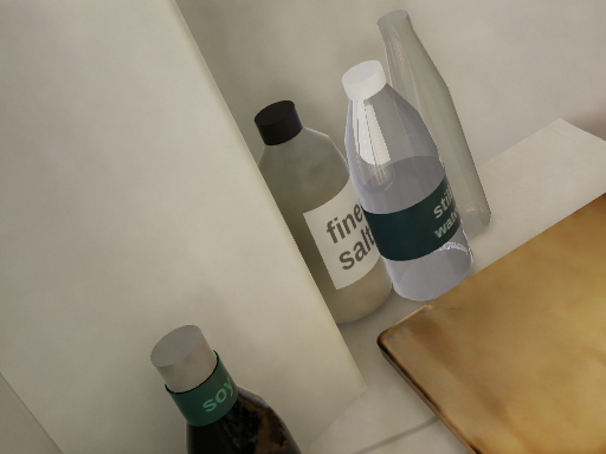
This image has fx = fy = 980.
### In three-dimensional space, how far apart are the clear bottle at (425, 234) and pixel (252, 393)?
My estimate is 24.6cm.

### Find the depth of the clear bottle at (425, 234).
It's roughly 85.0cm from the lens.

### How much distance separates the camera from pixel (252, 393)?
It's roughly 67.9cm from the lens.

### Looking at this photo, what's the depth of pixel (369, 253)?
Estimated at 88.9cm.

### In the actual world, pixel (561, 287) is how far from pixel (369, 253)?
Best guess: 17.3cm.

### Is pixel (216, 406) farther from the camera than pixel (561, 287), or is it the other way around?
It would be pixel (561, 287).

